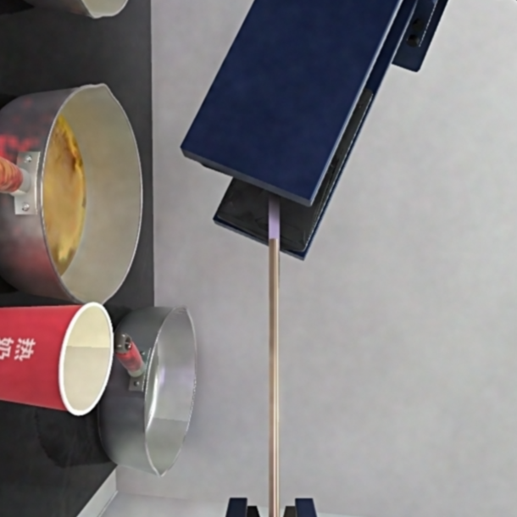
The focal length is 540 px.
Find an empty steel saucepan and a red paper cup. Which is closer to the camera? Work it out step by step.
Empty steel saucepan: at (164, 388), depth ~ 94.7 cm
Red paper cup: at (56, 369), depth ~ 39.5 cm
Comparison: 39.5 < 94.7
Closer: red paper cup
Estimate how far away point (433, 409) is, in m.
0.949
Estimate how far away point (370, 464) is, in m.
0.978
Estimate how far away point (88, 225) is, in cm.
66.6
